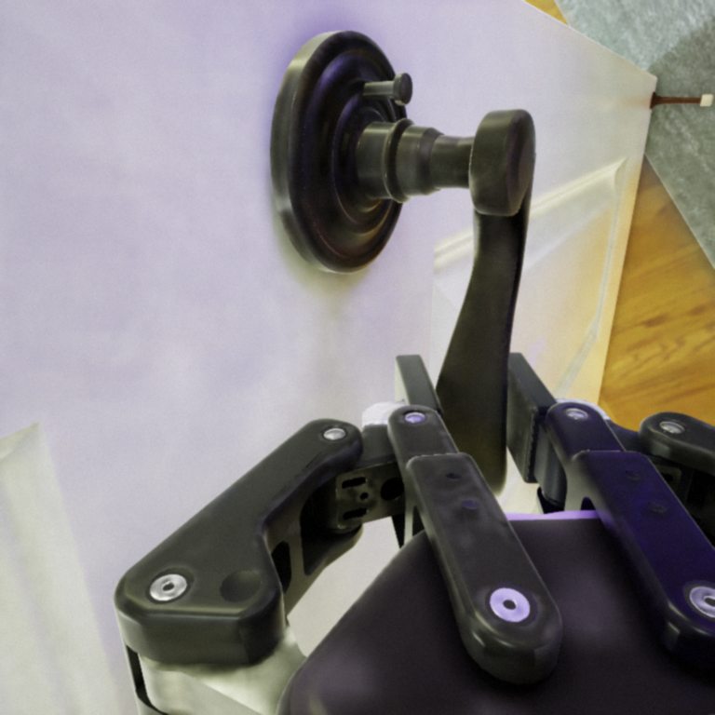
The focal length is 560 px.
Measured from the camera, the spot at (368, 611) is 0.078 metres away.
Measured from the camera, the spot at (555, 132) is 0.372 metres away.
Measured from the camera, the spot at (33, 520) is 0.105 metres away.
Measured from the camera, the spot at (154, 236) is 0.112 metres away.
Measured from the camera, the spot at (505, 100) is 0.276 metres away.
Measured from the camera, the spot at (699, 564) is 0.075 metres away.
